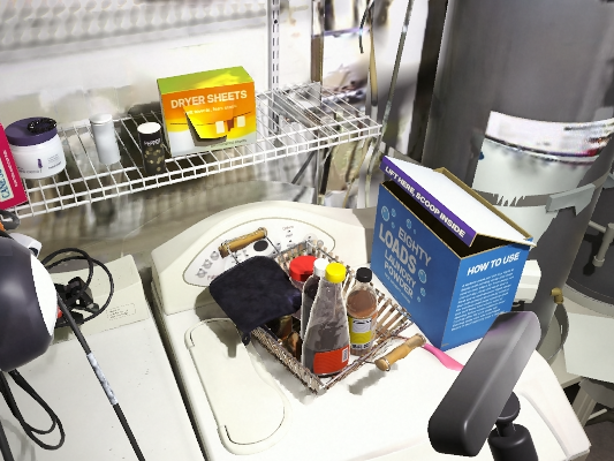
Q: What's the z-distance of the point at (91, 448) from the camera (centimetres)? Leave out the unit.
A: 97.8
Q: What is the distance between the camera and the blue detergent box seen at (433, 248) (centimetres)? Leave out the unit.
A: 110.8
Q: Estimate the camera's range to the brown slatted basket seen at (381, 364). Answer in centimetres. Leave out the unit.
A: 95.9
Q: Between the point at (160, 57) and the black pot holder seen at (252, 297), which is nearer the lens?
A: black pot holder seen at (252, 297)
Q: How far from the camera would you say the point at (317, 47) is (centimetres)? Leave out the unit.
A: 147.9
